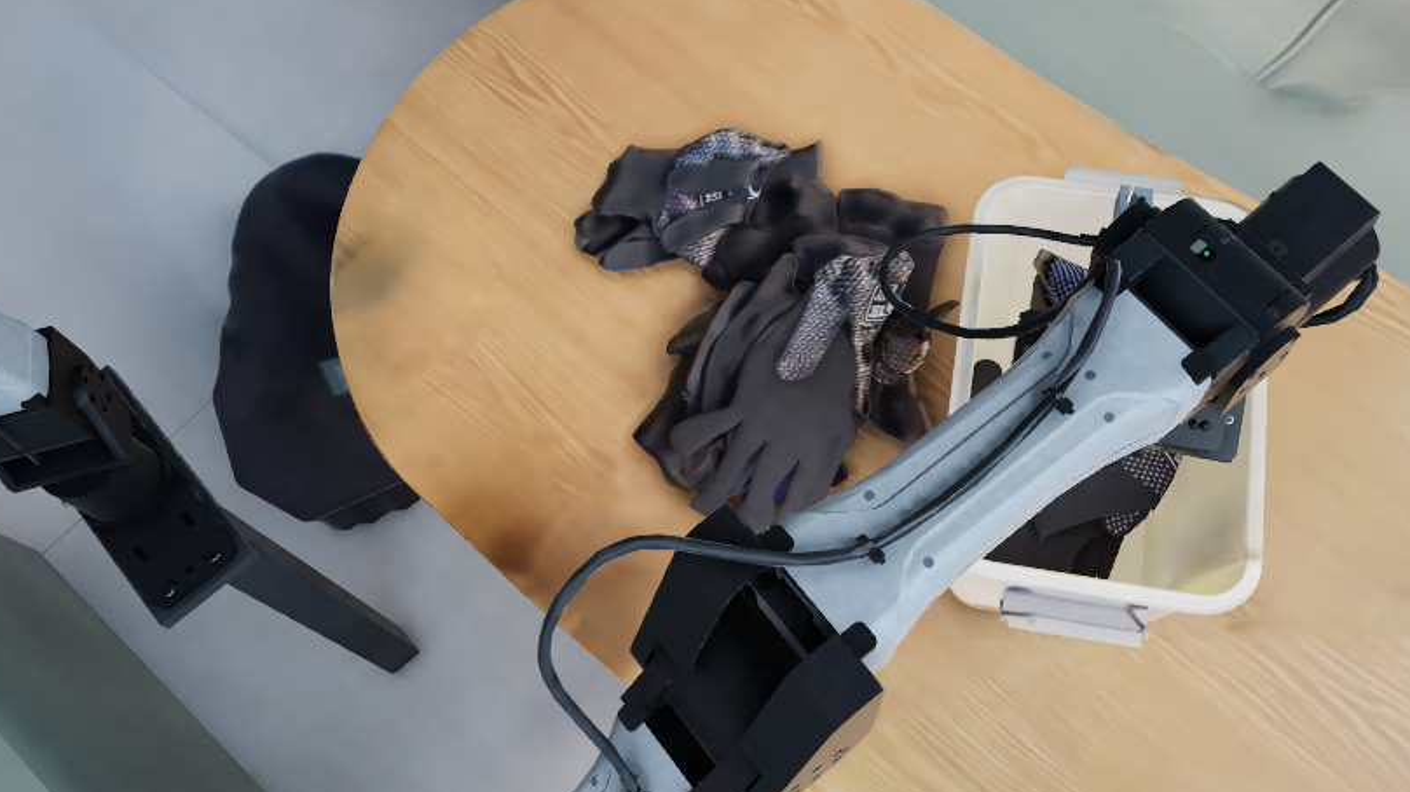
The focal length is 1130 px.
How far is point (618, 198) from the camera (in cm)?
91.2
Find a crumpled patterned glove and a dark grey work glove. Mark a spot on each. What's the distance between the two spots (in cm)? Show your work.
Crumpled patterned glove: pixel (702, 204), depth ≈ 89.7 cm
Dark grey work glove: pixel (821, 430), depth ≈ 79.4 cm
Difference across the image ≈ 20.2 cm
Depth difference = 89.7 − 79.4 = 10.3 cm
Total distance = √(difference across the image² + depth difference²) = √(20.2² + 10.3²) = 22.7 cm
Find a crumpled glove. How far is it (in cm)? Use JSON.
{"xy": [862, 300], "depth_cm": 81.2}
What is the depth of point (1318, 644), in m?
0.78
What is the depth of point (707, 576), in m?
0.42
